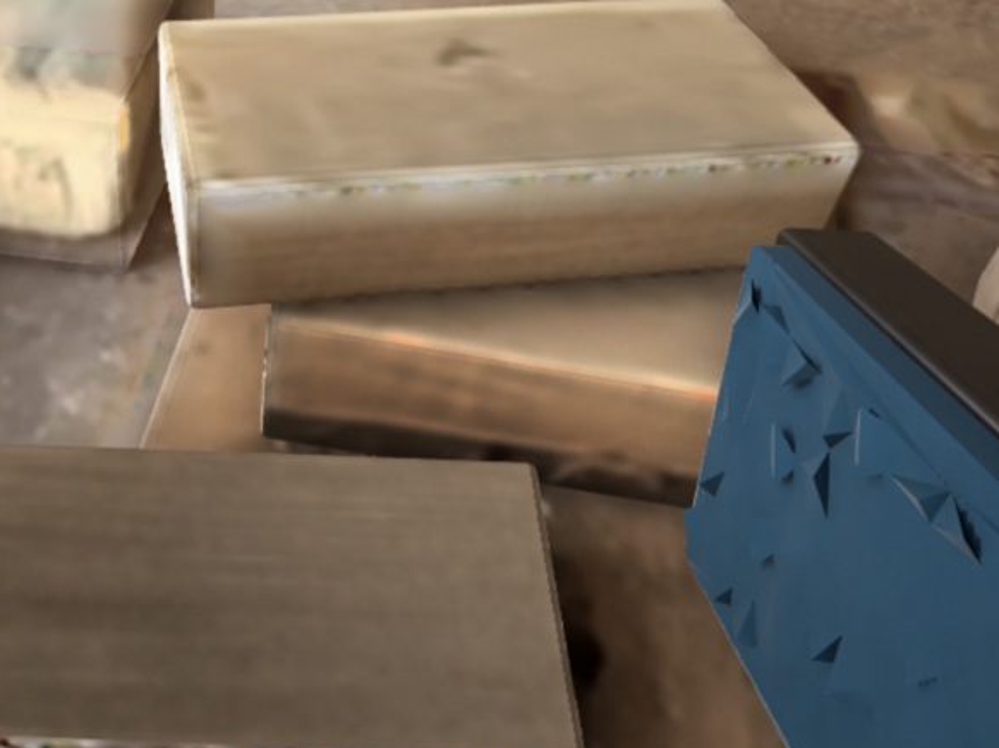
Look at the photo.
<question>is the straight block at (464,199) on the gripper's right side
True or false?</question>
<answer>true</answer>
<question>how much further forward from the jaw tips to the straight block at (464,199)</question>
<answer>2.0 centimetres.</answer>
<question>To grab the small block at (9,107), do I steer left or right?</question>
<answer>Left, I think.</answer>
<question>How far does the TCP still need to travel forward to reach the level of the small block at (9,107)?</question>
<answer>Approximately 6.1 centimetres.</answer>
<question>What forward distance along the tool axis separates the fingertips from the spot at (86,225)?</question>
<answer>Something like 6.6 centimetres.</answer>
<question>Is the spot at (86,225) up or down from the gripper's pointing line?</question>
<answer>It's down in the gripper's frame.</answer>
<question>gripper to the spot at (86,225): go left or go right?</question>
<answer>From what I can see, left.</answer>
